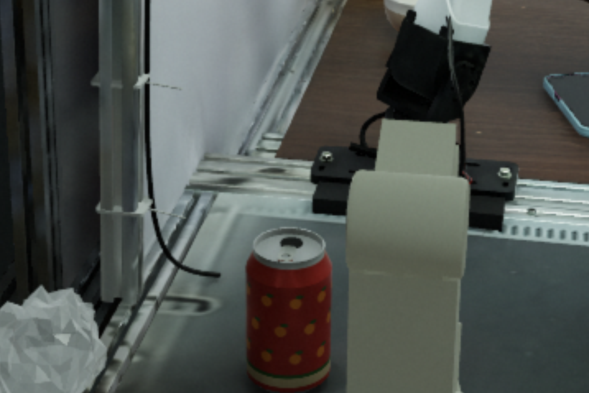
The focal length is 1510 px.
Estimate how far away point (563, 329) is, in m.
1.256
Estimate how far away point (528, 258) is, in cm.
136.7
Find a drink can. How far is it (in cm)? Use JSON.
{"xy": [303, 346], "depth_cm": 113.9}
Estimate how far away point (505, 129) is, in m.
1.637
